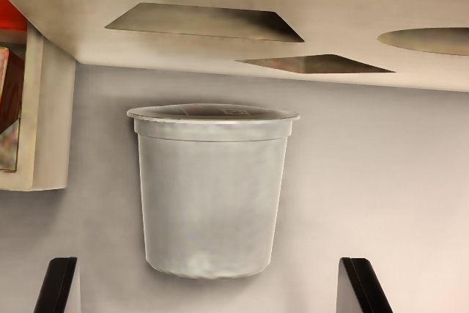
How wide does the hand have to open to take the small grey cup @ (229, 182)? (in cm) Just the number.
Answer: 3.9
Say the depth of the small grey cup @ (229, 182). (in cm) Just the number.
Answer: 22.9
